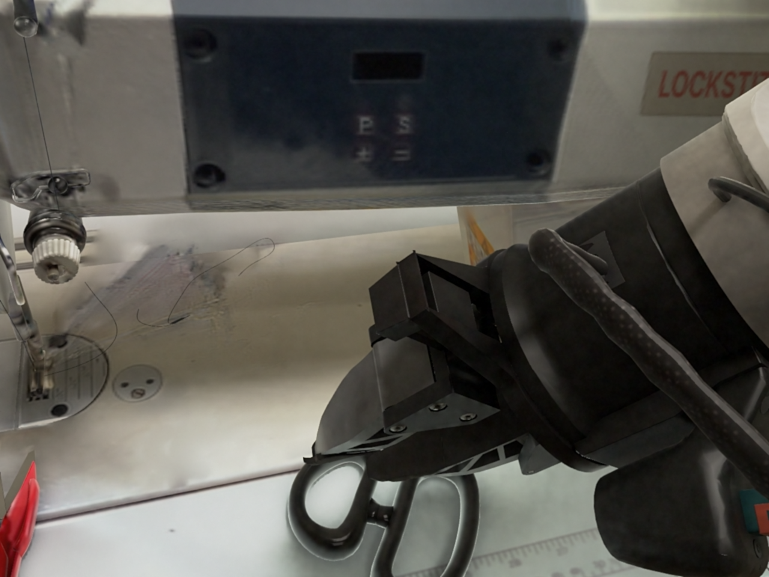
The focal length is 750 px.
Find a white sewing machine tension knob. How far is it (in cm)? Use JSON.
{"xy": [68, 253], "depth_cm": 28.2}
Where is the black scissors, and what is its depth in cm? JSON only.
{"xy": [316, 535], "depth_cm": 33.5}
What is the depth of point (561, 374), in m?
0.216
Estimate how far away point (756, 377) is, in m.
0.195
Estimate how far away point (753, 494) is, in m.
0.194
